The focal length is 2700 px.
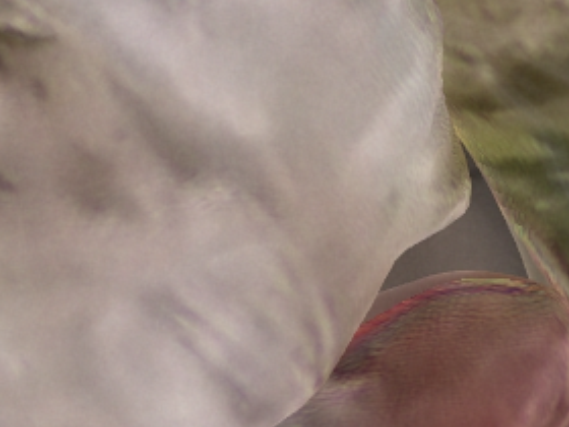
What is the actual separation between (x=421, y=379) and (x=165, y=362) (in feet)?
0.197

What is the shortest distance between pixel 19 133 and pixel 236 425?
0.241 ft

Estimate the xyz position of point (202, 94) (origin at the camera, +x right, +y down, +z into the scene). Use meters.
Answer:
(-0.014, -0.021, 0.466)

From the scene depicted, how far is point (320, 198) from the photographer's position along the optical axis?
454mm

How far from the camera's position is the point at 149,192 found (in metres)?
0.461

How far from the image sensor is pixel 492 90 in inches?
21.53

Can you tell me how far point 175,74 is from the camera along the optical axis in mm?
469

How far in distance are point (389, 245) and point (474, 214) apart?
116mm

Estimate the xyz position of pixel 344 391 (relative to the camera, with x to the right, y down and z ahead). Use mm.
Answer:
(11, 31, 474)

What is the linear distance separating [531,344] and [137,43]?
0.090 meters

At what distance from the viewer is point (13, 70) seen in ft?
1.597

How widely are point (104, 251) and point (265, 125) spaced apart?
0.116 feet

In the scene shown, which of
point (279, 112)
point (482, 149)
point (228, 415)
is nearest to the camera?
point (228, 415)

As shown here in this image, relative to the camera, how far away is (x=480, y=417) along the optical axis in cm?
47.7

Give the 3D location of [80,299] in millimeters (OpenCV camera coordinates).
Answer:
(-34, 14, 450)

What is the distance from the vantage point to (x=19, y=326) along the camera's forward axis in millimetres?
449

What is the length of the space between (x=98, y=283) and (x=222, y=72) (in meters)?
0.044

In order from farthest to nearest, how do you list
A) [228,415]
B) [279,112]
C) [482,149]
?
[482,149], [279,112], [228,415]

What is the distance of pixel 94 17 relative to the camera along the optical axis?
0.478 metres

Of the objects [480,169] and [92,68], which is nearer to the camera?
[92,68]

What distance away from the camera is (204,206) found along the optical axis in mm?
454

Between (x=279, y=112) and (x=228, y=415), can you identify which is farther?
(x=279, y=112)

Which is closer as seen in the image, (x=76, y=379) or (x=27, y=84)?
(x=76, y=379)
